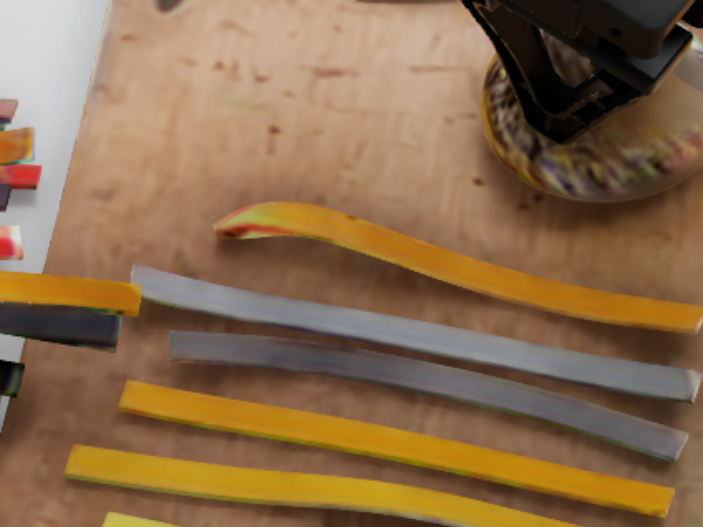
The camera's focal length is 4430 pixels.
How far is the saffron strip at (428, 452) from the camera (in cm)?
110.2
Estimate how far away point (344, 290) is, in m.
1.119
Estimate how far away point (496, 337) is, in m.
1.105
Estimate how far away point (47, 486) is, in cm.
108.2
